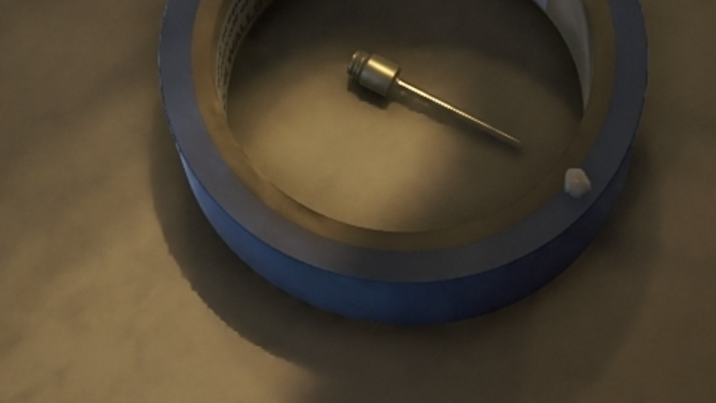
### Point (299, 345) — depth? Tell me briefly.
About 34.0 centimeters.

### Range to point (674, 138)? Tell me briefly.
Its depth is about 35.8 centimeters.

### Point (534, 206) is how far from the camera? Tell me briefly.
Depth: 32.3 centimeters.

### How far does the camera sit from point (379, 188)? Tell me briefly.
Looks like 35.3 centimeters.

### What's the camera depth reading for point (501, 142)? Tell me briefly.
Close to 35.8 centimeters.

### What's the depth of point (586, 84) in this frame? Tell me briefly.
The depth is 35.3 centimeters.

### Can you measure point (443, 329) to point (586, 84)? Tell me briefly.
~5.7 centimeters

